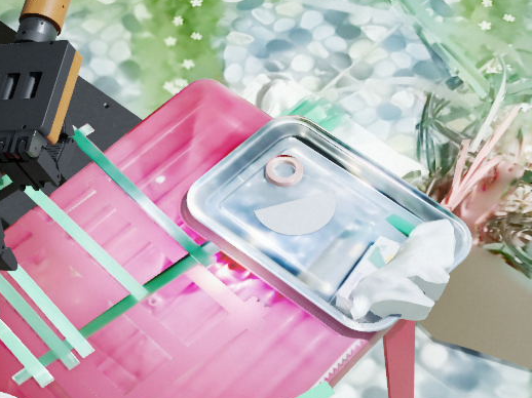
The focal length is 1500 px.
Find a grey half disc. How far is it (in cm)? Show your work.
Position in the image: (308, 221)
Opposite edges: (265, 226), (335, 208)
Size in the image = √((335 − 265)² + (226 − 208)²) = 72 px
Physical size ≈ 8.8 cm
Distance from the camera = focal length × physical size / size in the image = 1500 × 8.8 / 72 = 183.3 cm
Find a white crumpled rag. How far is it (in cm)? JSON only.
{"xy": [435, 244], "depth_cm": 170.4}
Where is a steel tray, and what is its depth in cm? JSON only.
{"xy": [325, 269], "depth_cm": 174.0}
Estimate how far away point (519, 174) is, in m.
2.380
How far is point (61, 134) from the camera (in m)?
1.687
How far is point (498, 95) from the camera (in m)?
2.445
